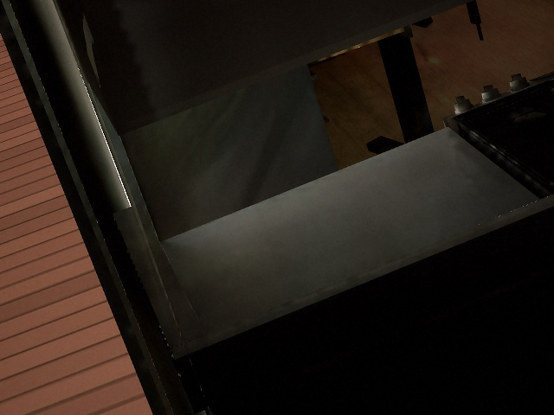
> Distance of the spot at (190, 144) from the lens in feet? Just the number.
12.6
> Distance of the spot at (541, 60) from the lens in feet? Just the number.
17.4
> Distance of the spot at (357, 386) from the lens in feet? Just the number.
7.3
> Distance of the spot at (415, 166) from the lens in feet? Just the number.
8.8
> Distance of the spot at (223, 305) from the lens in feet? Just the number.
7.8
